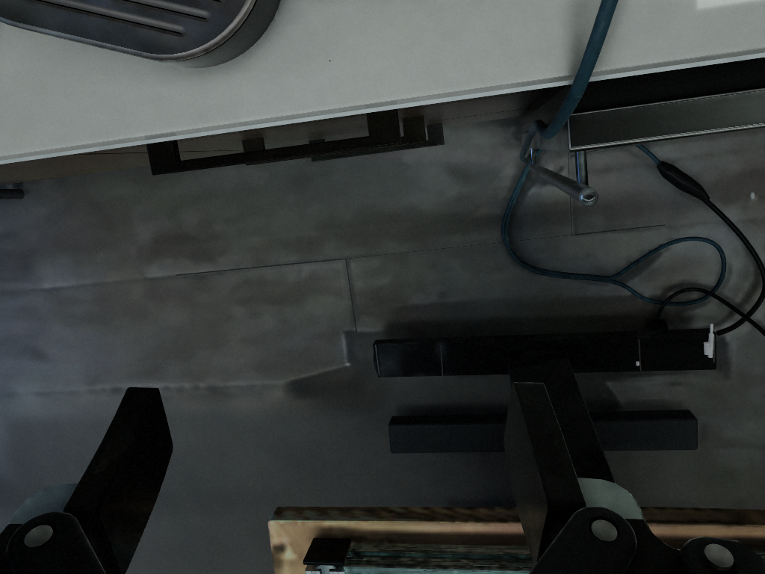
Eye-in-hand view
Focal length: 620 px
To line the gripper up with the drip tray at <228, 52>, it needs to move 0.081 meters to the left.
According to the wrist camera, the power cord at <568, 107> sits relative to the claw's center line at 0.005 meters up.
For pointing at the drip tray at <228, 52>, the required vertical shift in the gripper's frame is up.
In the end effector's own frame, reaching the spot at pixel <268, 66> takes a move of 0.060 meters to the left, 0.024 meters up and 0.271 meters forward.
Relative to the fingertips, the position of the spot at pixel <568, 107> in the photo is higher.
